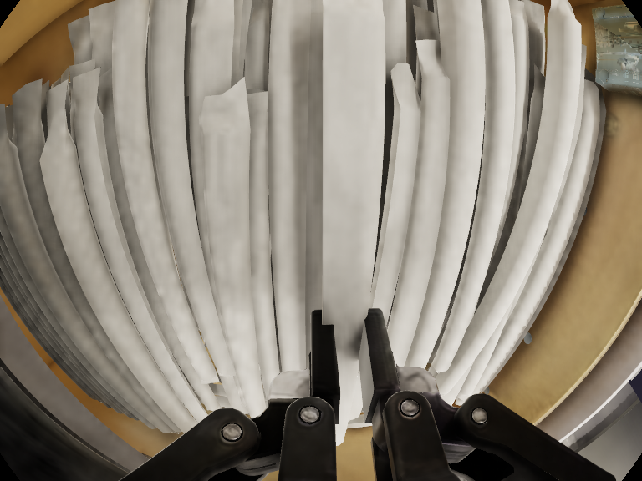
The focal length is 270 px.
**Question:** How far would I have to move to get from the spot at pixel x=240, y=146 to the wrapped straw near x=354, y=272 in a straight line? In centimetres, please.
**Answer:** Approx. 5.1 cm.

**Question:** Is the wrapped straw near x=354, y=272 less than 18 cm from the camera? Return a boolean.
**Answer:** True

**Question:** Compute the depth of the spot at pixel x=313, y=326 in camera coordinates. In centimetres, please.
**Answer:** Approx. 8.5 cm.

